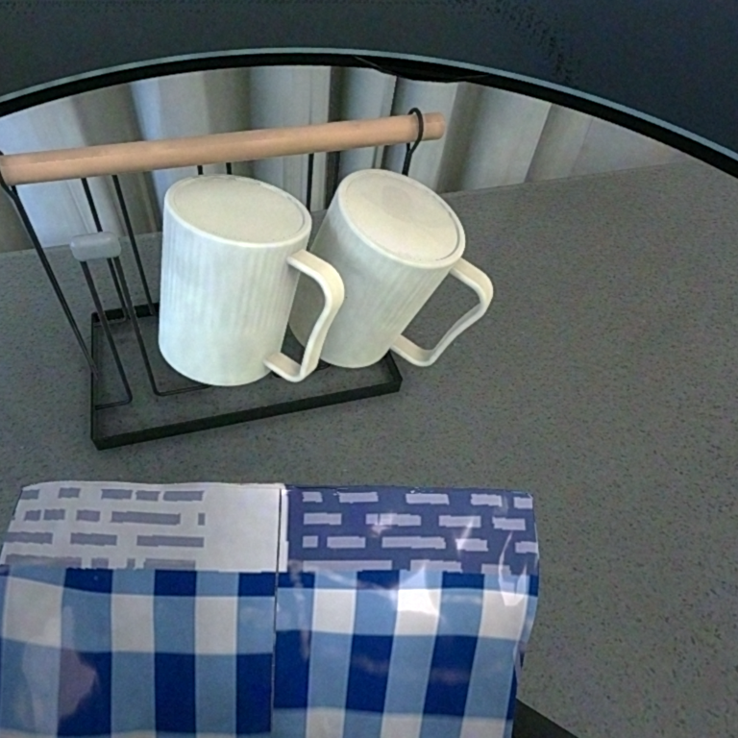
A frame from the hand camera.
- In the tool frame, what's the up-or-down component of the offset to the black metal cup rack at (352, 132) from the tool axis?
(A) 7 inches down
(B) 7 inches up
- B
- Which way should I jog the tool to line it up with the black metal cup rack at (352, 132), left or right?
(A) left
(B) right
- B
- What forward distance along the gripper's pointing direction separates the fingertips from the black metal cup rack at (352, 132)?
(A) 12 inches
(B) 8 inches
(C) 5 inches
- B
